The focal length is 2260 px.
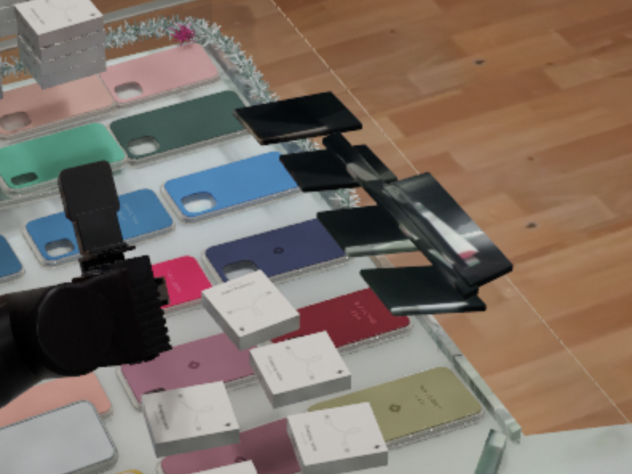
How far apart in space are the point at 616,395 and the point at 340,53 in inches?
41.04

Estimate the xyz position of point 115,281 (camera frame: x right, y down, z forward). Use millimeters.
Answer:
(-164, 37, 1845)

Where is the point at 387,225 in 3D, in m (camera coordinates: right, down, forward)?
(0.073, -0.012, 2.338)

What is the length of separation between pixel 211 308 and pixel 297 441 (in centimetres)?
21.4

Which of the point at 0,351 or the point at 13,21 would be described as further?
the point at 13,21

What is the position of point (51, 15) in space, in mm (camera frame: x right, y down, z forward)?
(-297, -250, 2539)

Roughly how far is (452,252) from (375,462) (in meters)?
0.274

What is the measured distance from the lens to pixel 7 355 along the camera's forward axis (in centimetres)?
182.2

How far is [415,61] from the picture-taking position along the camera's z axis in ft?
14.127

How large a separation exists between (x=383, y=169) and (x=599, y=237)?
1.546 meters

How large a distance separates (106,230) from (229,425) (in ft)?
0.816

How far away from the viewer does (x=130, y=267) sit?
1.908 meters

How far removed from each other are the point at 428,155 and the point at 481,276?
6.058ft

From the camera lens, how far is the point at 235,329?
2214mm

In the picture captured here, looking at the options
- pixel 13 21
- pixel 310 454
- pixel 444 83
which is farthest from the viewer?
pixel 444 83

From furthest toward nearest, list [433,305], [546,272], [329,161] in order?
[546,272] > [329,161] > [433,305]

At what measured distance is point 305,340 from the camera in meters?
2.202

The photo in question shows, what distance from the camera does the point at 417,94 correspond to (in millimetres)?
4221

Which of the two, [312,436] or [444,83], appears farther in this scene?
[444,83]

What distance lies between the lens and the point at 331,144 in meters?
2.413

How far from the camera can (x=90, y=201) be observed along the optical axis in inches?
77.70

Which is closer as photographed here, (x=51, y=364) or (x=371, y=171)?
(x=51, y=364)

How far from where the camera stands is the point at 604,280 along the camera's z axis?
3809 millimetres
